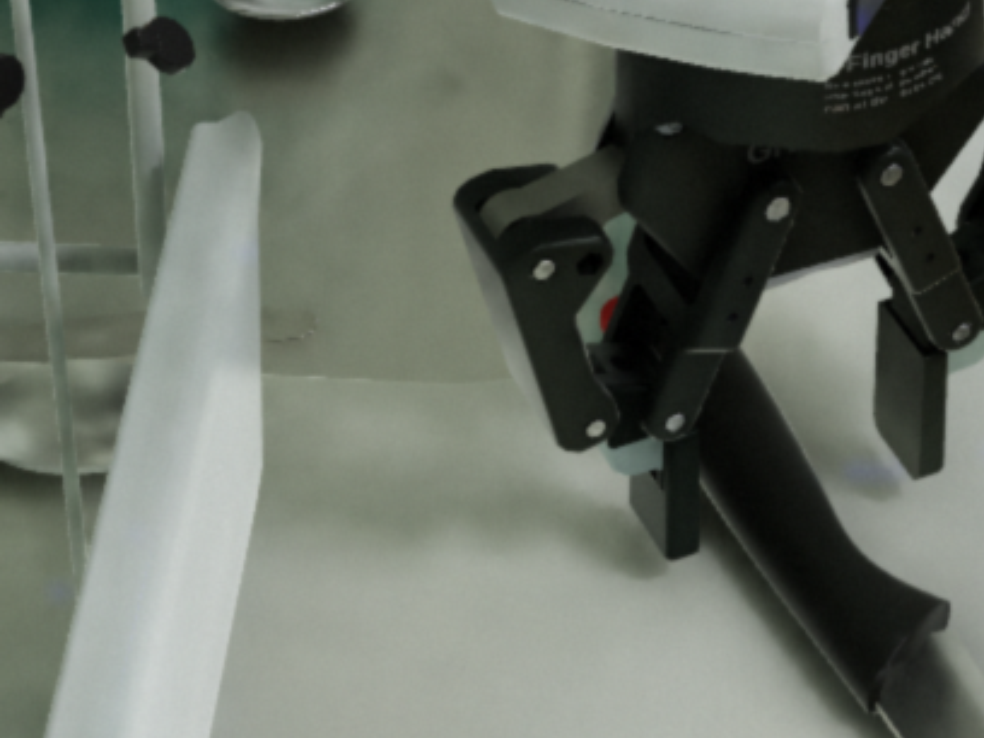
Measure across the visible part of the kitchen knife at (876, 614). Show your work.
Real size ≈ 2.4 cm
Edges: (824, 654), (914, 586)
Size in pixels = √((914 - 824)² + (654 - 586)²) = 113 px
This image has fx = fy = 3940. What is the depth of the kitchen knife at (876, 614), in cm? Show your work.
Distance from the camera = focal length · real size / size in pixels = 3940 · 2.4 / 113 = 83.7 cm
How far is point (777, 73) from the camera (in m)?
0.672
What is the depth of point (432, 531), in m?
0.858
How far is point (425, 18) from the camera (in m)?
1.238
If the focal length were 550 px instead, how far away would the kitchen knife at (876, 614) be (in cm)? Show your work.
Distance from the camera = focal length · real size / size in pixels = 550 · 2.4 / 113 = 11.7 cm
